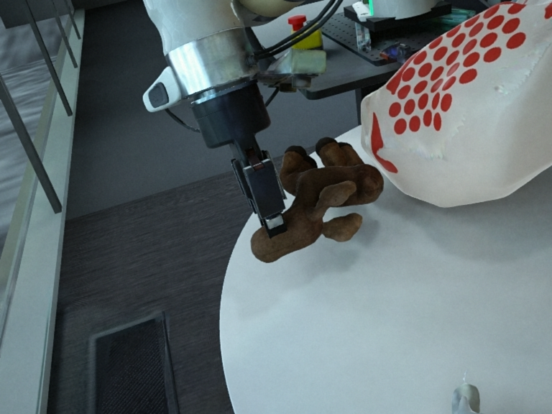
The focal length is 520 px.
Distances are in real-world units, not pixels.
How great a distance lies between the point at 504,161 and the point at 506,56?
104 mm

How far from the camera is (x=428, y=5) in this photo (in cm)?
108.2

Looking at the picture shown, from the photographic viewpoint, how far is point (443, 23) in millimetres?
1136

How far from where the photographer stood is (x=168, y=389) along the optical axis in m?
1.52

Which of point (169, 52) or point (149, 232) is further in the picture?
point (149, 232)

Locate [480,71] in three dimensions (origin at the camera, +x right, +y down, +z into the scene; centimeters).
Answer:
(21.0, -13.9, 53.8)

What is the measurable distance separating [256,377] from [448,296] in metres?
0.21

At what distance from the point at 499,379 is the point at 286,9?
40.8 centimetres

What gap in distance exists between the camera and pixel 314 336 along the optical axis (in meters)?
0.53

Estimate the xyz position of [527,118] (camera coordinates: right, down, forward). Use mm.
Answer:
(244, -85, 508)

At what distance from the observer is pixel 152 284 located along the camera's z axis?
196.3cm

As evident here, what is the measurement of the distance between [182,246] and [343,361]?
1.72m

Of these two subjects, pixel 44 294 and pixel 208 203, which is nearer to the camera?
pixel 44 294

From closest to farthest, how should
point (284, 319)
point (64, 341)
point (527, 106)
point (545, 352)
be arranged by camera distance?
point (545, 352) → point (527, 106) → point (284, 319) → point (64, 341)

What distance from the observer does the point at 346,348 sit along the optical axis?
50.6 cm

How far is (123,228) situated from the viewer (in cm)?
235.7

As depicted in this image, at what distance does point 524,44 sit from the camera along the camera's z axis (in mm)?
512
